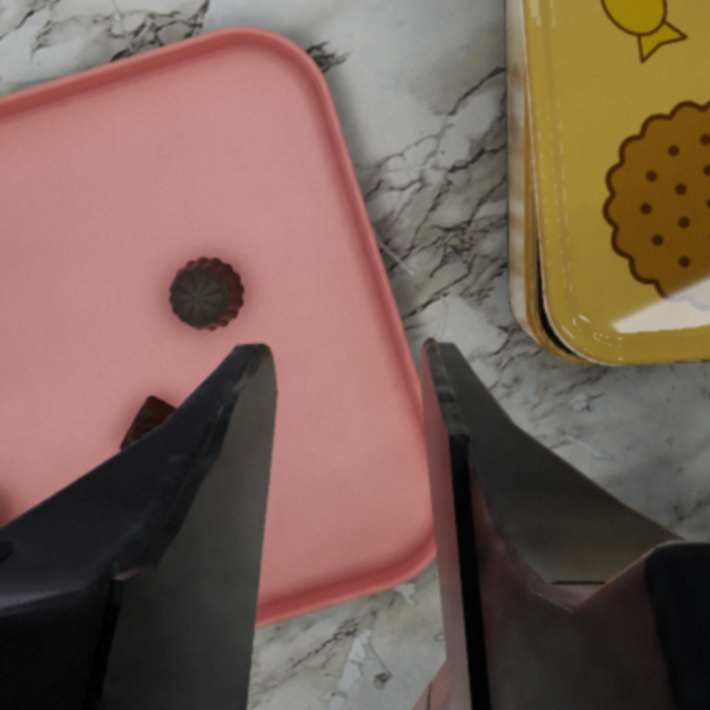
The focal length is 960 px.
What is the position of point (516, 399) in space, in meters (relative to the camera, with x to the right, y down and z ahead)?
(0.063, 0.017, 0.379)

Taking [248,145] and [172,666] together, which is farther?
[248,145]

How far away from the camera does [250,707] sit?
401 millimetres

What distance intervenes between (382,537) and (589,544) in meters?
0.315

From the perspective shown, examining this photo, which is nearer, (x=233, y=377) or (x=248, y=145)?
(x=233, y=377)

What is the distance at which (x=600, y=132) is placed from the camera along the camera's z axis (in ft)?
0.863

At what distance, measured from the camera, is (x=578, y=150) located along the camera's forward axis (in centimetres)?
26.4

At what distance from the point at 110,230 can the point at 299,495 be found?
12.7cm

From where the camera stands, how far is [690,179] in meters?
0.260

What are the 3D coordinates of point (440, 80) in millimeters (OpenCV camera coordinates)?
(33, -106, 364)

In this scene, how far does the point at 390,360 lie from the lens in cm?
37.6

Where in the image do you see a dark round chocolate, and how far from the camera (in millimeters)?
[201,286], 357 millimeters

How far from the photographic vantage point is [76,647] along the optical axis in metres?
0.067

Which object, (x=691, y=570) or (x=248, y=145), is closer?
(x=691, y=570)

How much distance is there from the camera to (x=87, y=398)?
1.258 ft

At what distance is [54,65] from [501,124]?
17.6cm

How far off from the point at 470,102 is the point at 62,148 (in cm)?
15.9

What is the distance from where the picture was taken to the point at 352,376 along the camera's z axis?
1.239 ft
